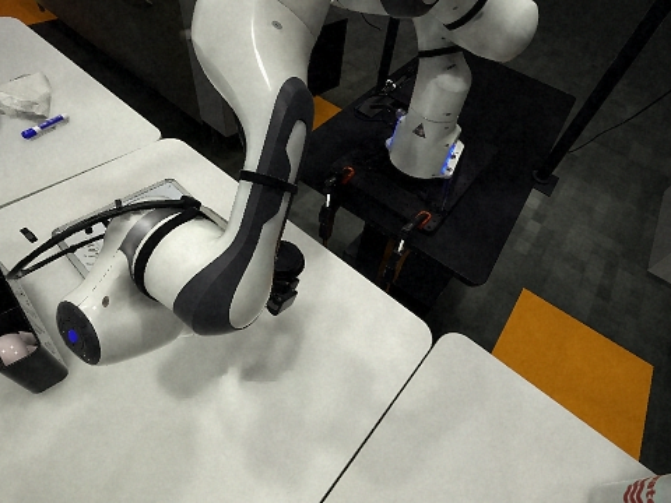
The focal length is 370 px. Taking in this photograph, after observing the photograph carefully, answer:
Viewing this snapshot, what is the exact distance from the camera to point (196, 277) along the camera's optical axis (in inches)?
13.42

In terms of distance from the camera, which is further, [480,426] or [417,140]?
[417,140]

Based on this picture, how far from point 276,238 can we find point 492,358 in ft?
2.003

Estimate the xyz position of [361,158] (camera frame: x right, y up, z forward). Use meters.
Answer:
(0.069, 0.237, 0.948)

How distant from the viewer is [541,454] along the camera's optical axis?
2.181 feet

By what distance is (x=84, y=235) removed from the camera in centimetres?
83.9

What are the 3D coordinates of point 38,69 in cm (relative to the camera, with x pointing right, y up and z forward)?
(-91.4, 56.5, 122.2)

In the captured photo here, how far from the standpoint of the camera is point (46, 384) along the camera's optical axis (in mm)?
649

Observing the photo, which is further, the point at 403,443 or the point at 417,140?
the point at 417,140

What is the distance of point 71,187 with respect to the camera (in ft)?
3.068

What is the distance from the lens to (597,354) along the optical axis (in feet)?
5.306

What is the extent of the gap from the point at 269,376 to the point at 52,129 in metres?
0.917

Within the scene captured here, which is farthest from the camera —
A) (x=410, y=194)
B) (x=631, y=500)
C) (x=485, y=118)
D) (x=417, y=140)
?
(x=485, y=118)

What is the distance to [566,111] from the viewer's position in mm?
1257

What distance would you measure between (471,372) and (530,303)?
1.202 m

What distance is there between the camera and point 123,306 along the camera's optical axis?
38.1 cm

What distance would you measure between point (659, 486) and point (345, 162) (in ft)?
2.723
